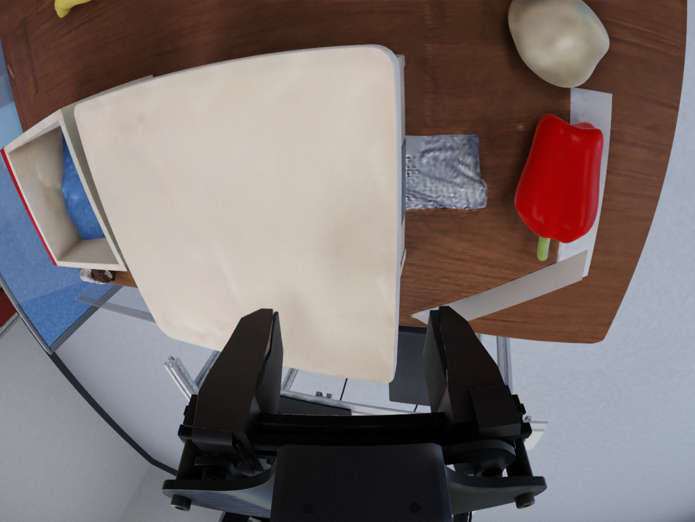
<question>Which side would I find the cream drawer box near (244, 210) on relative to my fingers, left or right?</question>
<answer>Relative to the end effector, the cream drawer box near (244, 210) falls on the left.</answer>
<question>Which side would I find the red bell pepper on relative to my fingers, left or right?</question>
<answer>Relative to the end effector, the red bell pepper falls on the right.</answer>
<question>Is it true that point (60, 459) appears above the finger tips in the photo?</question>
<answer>No.</answer>
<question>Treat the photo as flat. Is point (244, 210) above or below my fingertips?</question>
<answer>In the photo, point (244, 210) is above the fingertips.</answer>
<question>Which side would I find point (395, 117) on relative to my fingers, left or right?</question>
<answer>Relative to the end effector, point (395, 117) falls on the right.</answer>
